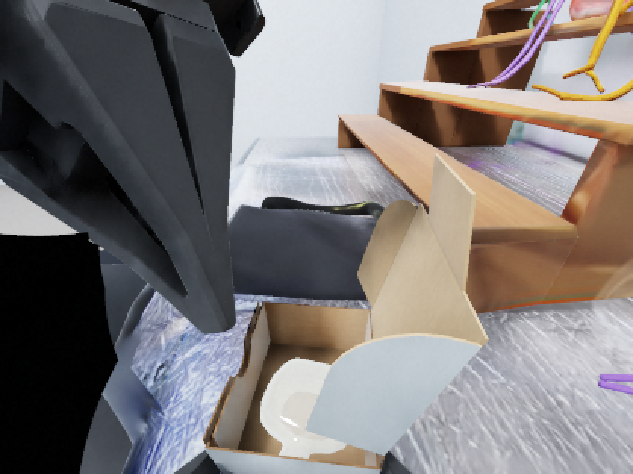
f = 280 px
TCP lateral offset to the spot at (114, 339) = 0.236 metres to the left
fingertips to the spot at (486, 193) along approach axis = 0.111 metres
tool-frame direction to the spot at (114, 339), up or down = down
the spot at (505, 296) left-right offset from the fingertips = 0.127 metres to the right
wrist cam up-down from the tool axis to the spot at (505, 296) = 0.045 metres up
